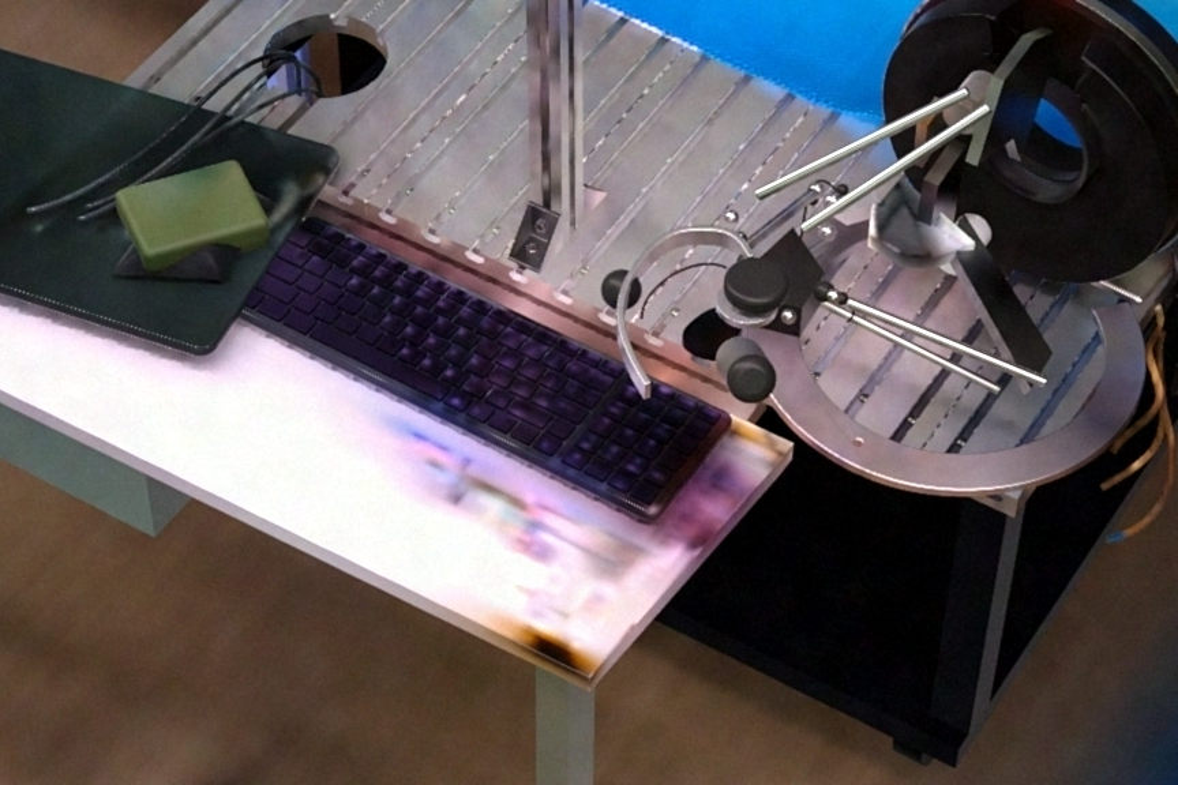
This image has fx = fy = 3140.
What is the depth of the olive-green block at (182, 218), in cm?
237.6
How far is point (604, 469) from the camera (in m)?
2.232
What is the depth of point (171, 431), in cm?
228.9
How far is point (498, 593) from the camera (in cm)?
218.5
